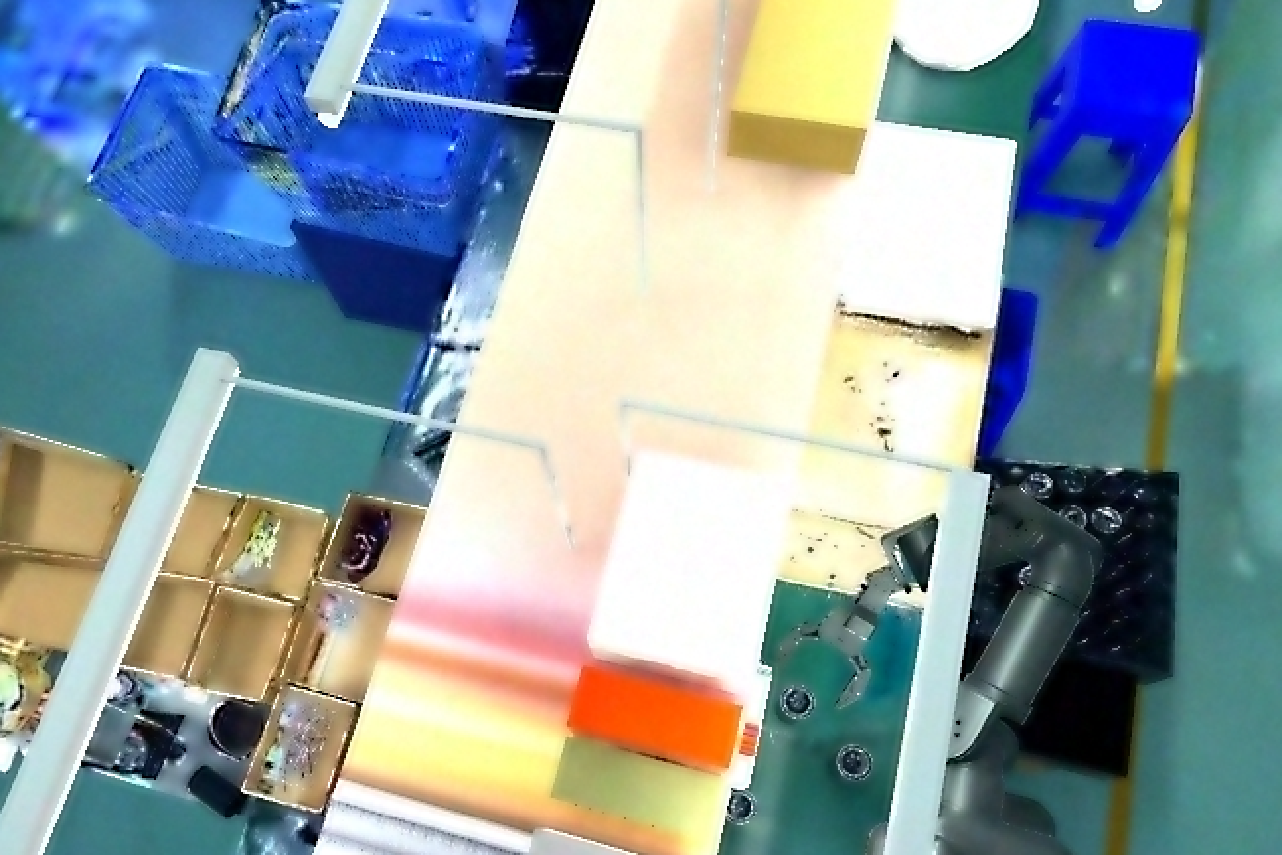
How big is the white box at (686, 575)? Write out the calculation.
Physical span ≈ 28.7 cm
Edge pixels: (664, 674), (711, 464)
Apparent span = sqrt((711 - 664)^2 + (674 - 464)^2) = 215 px
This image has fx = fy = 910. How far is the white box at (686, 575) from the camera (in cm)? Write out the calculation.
Distance = focal length * physical span / apparent span = 910 * 28.7 / 215 = 121.5 cm
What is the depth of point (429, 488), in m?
1.957
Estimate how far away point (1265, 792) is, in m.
2.302
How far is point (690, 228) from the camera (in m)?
1.474
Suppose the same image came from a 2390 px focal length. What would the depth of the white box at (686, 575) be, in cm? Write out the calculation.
Distance = focal length * physical span / apparent span = 2390 * 28.7 / 215 = 319.0 cm
